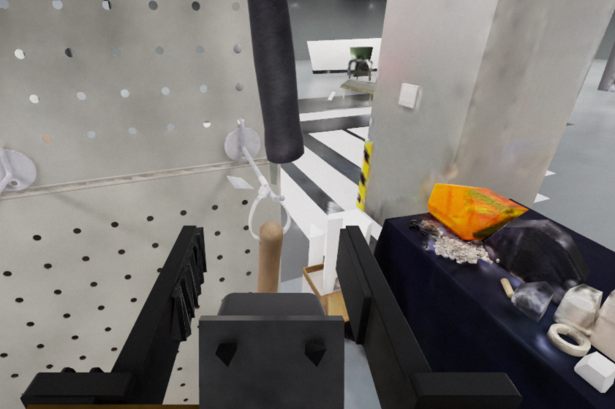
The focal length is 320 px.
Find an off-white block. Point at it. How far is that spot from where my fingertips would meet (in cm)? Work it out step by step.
Where the fingertips would meet: at (270, 249), depth ≈ 16.5 cm
Off-white block: at (572, 307), depth ≈ 86.0 cm
Forward = object depth − fingertip depth = 86.0 − 16.5 = 69.5 cm
Right of the fingertips ≈ 82.5 cm
Down from the fingertips ≈ 31.8 cm
Distance = √(forward² + right² + down²) = √(69.5² + 82.5² + 31.8²) = 112.5 cm
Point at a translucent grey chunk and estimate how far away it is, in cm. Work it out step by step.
Position in the image: (528, 297)
Edge pixels: (522, 311), (546, 281)
Size in pixels = √((546 − 522)² + (311 − 281)²) = 38 px
Physical size ≈ 11.3 cm
Distance from the camera = focal length × physical size / size in pixels = 320 × 11.3 / 38 = 95.2 cm
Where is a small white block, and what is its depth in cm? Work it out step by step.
Position in the image: (591, 369)
Edge pixels: (587, 382), (606, 358)
Size in pixels = √((606 − 587)² + (382 − 358)²) = 31 px
Physical size ≈ 7.2 cm
Distance from the camera = focal length × physical size / size in pixels = 320 × 7.2 / 31 = 74.3 cm
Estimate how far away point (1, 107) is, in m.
0.21
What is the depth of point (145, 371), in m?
0.10
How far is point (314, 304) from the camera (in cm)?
6.9
